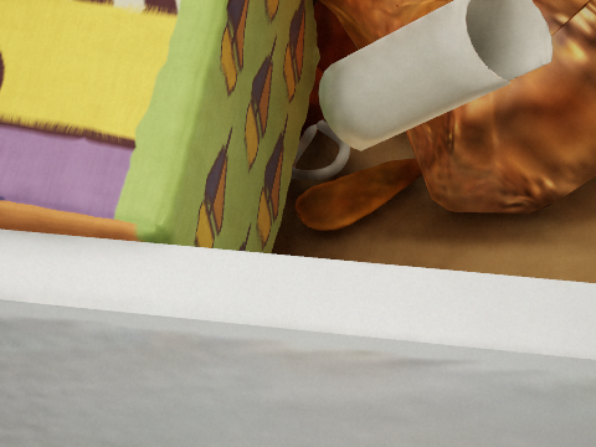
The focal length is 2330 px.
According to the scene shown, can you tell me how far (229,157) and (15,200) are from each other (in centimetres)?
4.1

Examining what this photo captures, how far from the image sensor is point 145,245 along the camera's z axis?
31.9 cm

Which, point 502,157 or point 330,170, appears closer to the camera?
point 502,157

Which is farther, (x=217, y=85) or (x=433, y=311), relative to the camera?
(x=217, y=85)

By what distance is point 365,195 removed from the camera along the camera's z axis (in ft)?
1.347

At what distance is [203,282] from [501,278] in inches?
1.58

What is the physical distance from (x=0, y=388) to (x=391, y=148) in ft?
0.372

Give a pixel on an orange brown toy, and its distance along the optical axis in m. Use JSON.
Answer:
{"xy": [338, 198], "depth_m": 0.411}

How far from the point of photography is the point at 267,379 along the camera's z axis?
316 mm

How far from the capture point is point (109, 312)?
31.3 centimetres

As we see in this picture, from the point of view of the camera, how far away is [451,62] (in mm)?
340

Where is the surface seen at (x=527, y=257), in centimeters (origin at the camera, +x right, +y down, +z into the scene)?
(3.9, 0.6, 39.4)

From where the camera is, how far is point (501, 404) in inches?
12.05

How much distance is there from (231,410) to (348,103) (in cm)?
6.3

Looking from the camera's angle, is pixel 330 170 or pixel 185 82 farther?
pixel 330 170

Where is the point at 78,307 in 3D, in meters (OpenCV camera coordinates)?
(-0.029, 0.011, 0.314)

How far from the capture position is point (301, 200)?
413mm

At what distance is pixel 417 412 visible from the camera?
0.313 m
